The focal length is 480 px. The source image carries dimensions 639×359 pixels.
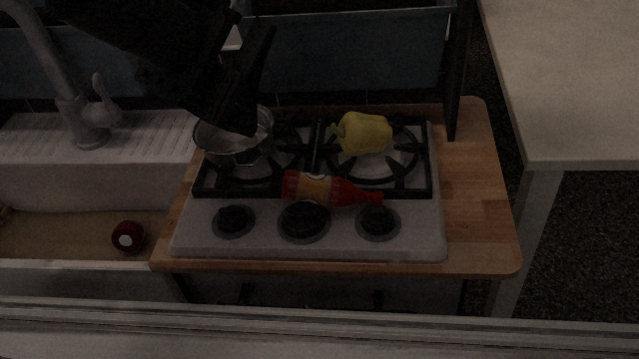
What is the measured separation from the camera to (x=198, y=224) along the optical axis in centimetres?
52.8

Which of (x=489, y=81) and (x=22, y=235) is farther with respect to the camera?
(x=489, y=81)

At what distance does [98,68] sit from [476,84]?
4.066ft

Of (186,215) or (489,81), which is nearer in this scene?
(186,215)

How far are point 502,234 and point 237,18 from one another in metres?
0.334

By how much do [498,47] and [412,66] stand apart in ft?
1.000

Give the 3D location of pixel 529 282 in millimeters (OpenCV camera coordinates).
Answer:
(456, 224, 1035)

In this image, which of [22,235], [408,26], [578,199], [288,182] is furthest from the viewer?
[578,199]

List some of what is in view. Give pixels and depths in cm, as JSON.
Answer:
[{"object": "tap lever", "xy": [101, 113], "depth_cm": 62.4}, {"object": "yellow bell pepper", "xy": [358, 136], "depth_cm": 51.9}, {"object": "stove knob", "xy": [295, 219], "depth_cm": 49.8}, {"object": "faucet", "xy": [61, 72], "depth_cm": 59.5}]

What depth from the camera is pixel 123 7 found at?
0.325 metres

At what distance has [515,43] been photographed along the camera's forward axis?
2.634 feet

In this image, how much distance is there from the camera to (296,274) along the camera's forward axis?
1.616 feet

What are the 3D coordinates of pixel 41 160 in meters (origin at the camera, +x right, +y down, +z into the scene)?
(-0.383, -0.027, 0.657)

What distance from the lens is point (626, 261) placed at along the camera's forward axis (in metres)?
1.046

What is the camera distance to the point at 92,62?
614mm

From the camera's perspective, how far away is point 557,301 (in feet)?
3.273

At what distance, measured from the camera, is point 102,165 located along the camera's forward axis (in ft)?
2.110

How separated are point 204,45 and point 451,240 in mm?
306
